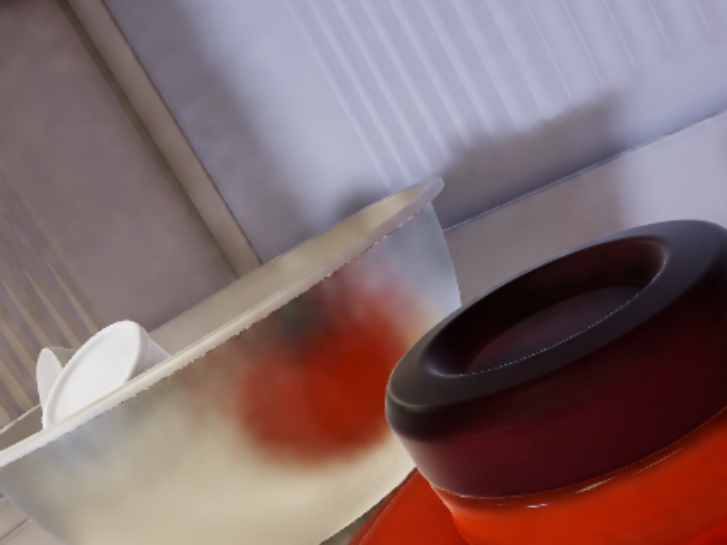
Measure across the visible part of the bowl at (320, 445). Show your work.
True size ~ 13.2 cm
Opposite edges: (61, 543), (459, 301)
Size in the image = sqrt((459 - 61)**2 + (543 - 301)**2) = 466 px
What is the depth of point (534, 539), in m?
0.10
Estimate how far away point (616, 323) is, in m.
0.10
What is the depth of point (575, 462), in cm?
9.3
